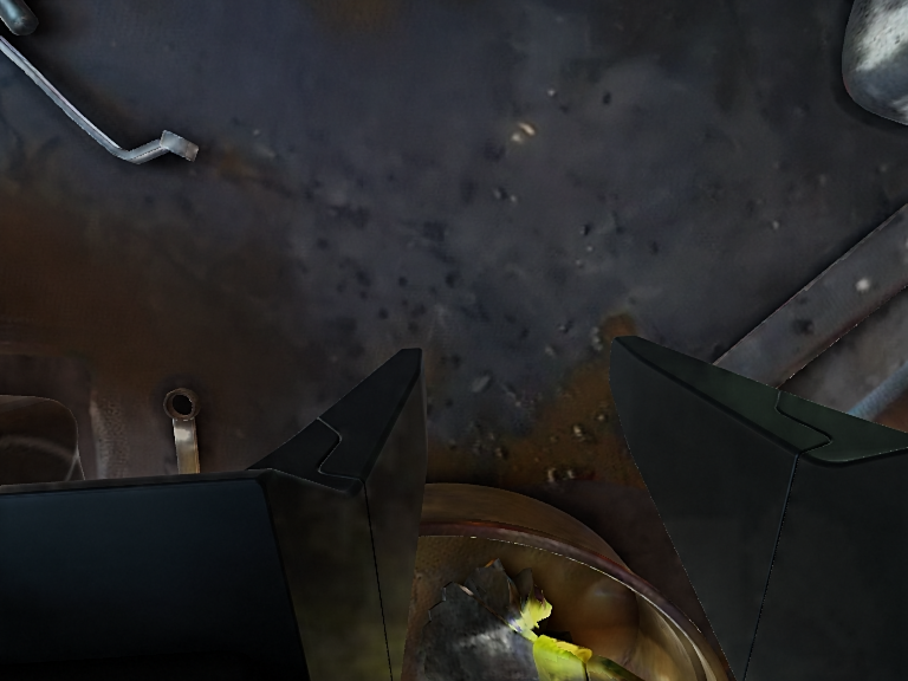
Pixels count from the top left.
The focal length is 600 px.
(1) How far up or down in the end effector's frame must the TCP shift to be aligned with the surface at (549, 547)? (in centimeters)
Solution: down by 7.9 centimeters
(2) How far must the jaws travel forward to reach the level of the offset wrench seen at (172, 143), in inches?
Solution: 5.2 inches
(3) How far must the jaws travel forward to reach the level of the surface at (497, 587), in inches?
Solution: 2.9 inches
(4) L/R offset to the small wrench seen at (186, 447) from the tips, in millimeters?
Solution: left by 116 millimeters
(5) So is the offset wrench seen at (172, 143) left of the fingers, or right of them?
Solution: left
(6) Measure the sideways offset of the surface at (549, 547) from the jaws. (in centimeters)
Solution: right by 1.8 centimeters
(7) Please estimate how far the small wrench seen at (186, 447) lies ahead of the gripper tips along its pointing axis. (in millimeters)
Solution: 103 millimeters
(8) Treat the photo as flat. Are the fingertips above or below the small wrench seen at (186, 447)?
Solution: above
